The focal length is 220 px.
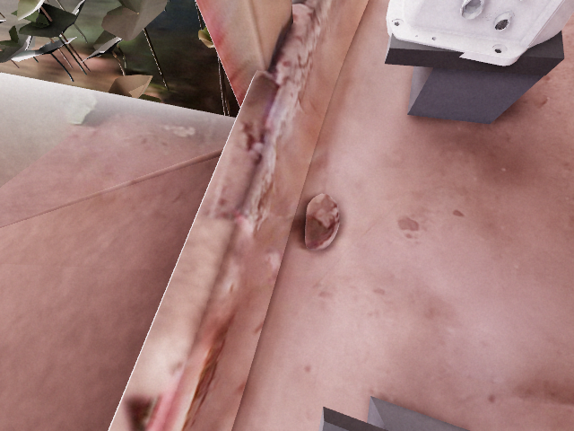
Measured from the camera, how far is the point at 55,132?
51.8 centimetres

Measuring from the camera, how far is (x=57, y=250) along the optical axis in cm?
42.3

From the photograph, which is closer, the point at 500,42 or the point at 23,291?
the point at 500,42

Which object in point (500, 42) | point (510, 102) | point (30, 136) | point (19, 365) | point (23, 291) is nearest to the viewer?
point (500, 42)

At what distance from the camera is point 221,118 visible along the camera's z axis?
0.470 metres

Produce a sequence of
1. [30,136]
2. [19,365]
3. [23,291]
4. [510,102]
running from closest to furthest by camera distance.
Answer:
[510,102] < [19,365] < [23,291] < [30,136]

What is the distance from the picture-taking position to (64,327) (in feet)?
1.237

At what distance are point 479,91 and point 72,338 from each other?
2.573 feet

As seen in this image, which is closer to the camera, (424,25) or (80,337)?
(424,25)

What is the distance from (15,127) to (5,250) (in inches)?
12.96

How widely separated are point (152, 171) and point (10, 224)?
0.321 m

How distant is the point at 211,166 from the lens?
437 mm

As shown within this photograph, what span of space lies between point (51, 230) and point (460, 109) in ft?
2.669

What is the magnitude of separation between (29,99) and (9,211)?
0.321 m

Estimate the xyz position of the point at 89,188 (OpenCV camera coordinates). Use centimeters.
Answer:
(-42.0, -5.8, 45.8)

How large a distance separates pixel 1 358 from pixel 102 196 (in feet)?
1.045

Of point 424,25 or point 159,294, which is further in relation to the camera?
point 159,294

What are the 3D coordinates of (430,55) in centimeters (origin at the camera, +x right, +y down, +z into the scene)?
(19.6, -21.9, 29.5)

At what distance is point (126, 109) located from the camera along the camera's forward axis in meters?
0.512

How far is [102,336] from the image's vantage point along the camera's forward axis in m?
0.365

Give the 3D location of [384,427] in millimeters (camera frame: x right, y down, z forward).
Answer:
(106, 230, 234)

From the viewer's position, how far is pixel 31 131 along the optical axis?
528 mm

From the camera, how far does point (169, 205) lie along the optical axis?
0.422m
